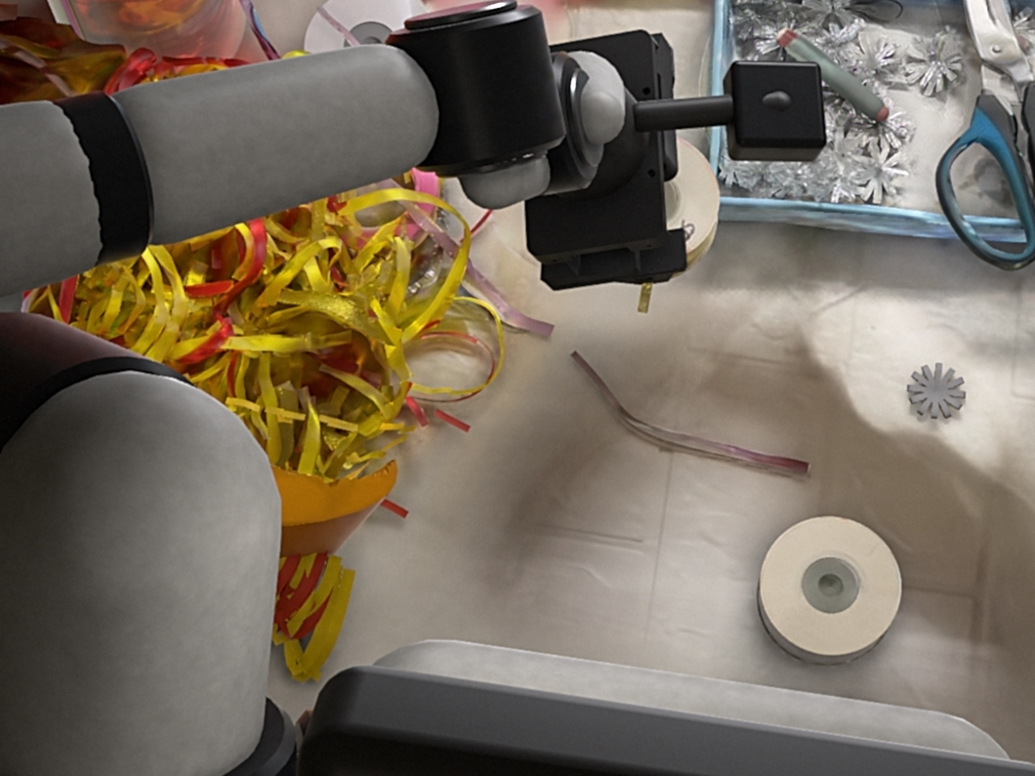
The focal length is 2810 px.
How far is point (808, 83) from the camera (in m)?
1.25
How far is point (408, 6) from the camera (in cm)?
145.3
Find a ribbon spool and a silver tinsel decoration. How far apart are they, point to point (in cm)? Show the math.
Ribbon spool: at (827, 591), depth ≈ 136.7 cm
Silver tinsel decoration: at (935, 77), depth ≈ 146.6 cm
Offset across the image ≈ 26.7 cm
Depth offset = 146.6 − 136.7 = 9.9 cm
Distance = √(offset across the image² + depth offset²) = √(26.7² + 9.9²) = 28.5 cm
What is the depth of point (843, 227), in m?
1.44
